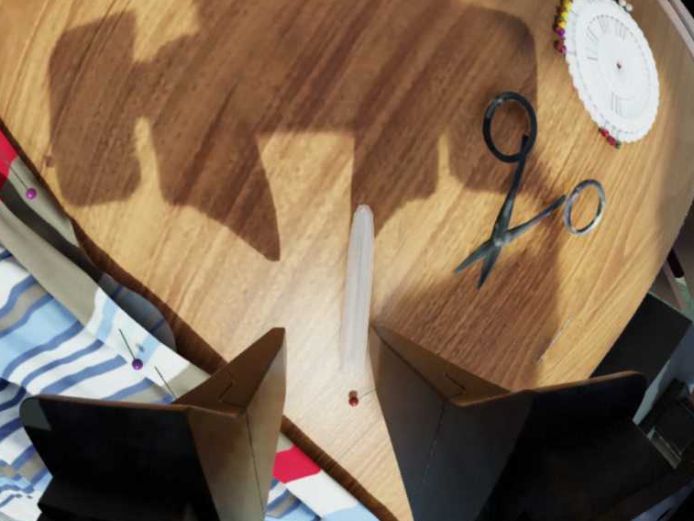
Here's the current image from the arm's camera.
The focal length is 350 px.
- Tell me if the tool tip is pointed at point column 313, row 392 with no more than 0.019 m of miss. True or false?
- False.
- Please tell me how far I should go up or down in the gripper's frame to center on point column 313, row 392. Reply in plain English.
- Move the gripper 0.045 m down.
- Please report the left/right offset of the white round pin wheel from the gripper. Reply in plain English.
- Maybe 0.156 m right.
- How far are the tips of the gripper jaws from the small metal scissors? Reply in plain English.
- That's about 0.083 m.
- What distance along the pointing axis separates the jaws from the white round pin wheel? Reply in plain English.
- About 0.028 m, forward only.
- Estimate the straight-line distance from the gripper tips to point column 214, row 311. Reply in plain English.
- Close to 0.054 m.
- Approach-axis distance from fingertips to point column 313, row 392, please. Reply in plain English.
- Approximately 0.032 m.
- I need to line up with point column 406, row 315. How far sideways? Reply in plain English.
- 0.035 m right, approximately.
